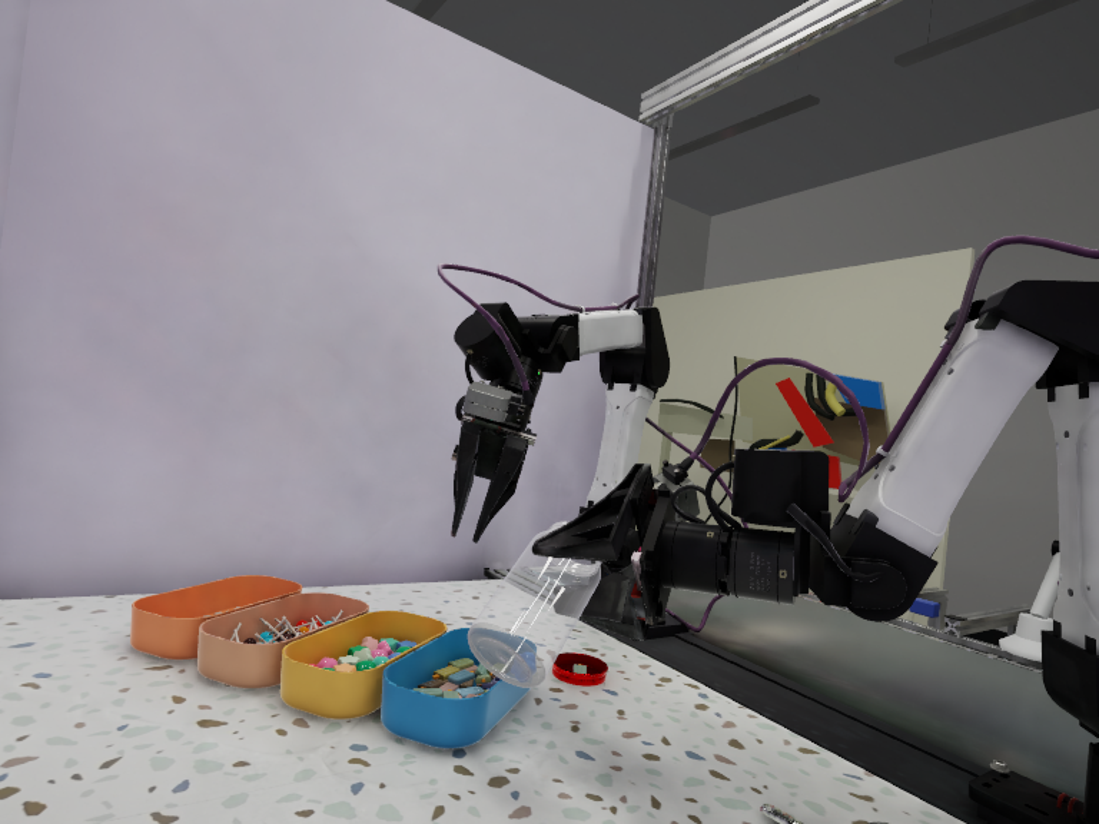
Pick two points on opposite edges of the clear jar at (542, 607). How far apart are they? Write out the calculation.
True size ≈ 6.9 cm
Edges: (503, 580), (573, 628)
Apparent size = √((573 - 503)² + (628 - 580)²) = 85 px
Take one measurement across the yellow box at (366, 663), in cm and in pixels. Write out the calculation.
True size ≈ 17.3 cm
Edges: (280, 697), (446, 633)
Apparent size = √((446 - 280)² + (697 - 633)²) = 178 px
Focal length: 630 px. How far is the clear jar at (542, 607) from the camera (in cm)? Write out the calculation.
Depth = focal length · true size / apparent size = 630 · 6.9 / 85 = 51.1 cm
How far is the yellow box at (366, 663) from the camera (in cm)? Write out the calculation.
Depth = focal length · true size / apparent size = 630 · 17.3 / 178 = 61.2 cm
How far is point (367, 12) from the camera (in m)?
1.027
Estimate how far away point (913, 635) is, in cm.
103.5
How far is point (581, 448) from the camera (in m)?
1.302
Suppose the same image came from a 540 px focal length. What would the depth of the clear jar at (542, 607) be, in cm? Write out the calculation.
Depth = focal length · true size / apparent size = 540 · 6.9 / 85 = 43.8 cm
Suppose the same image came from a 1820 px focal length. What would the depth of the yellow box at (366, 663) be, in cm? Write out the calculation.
Depth = focal length · true size / apparent size = 1820 · 17.3 / 178 = 176.9 cm
